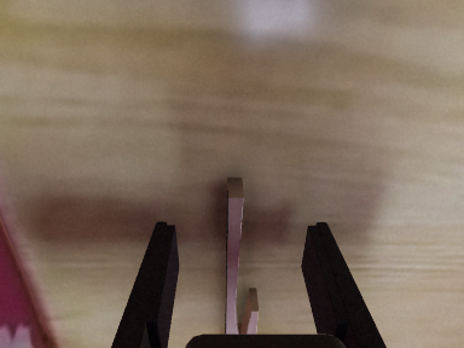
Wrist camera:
* **the spot at (187, 68) horizontal side vs hand:** Left
* **remaining stroke from the gripper tips to the wooden clamp at (233, 189):** 0.3 inches
* **the wooden clamp at (233, 189) side-to-side offset from the gripper axis:** 0.1 inches to the left
* **the spot at (48, 255) camera range:** 6.3 inches
